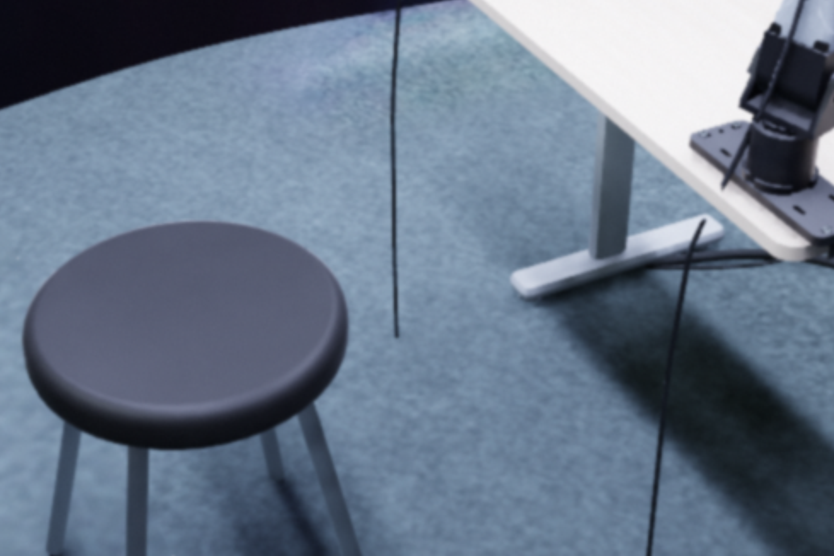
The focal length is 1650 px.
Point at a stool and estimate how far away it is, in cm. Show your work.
Location: (96, 355)
Opposite edges: (44, 402), (328, 385)
Apparent span = √((328 − 44)² + (402 − 385)²) = 285 px
Physical span ≈ 28.5 cm
Distance = focal length × physical span / apparent span = 1650 × 28.5 / 285 = 165.0 cm
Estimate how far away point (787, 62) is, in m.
1.48
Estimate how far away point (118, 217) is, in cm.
263.7
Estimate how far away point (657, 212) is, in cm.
260.7
